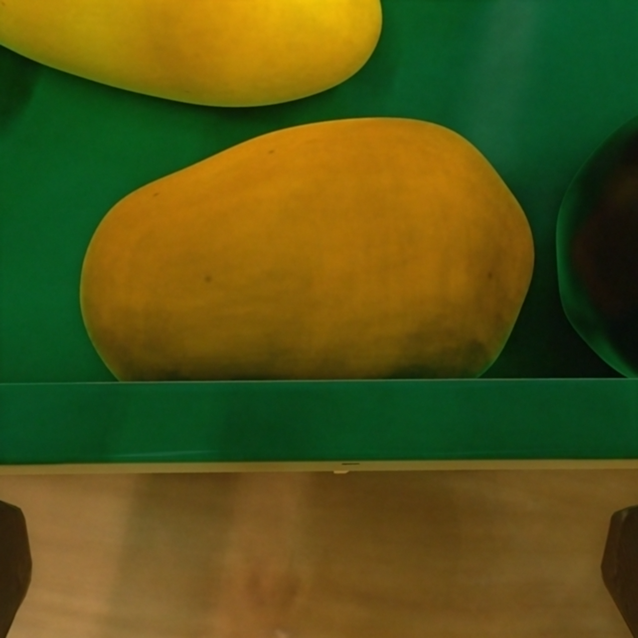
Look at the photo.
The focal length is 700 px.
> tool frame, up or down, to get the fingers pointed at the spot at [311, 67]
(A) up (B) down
A
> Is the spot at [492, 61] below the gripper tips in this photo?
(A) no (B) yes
A
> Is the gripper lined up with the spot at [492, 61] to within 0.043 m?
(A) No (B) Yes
A
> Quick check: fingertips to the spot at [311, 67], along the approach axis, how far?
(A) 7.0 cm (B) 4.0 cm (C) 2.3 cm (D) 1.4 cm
A
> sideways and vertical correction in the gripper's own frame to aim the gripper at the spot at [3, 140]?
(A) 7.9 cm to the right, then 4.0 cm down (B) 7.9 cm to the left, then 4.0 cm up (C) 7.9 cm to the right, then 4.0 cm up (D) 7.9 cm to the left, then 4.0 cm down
B
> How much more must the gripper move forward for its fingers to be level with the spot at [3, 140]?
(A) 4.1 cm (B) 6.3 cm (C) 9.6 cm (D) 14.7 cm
C
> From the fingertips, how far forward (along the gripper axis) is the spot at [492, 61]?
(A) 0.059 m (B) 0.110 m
B
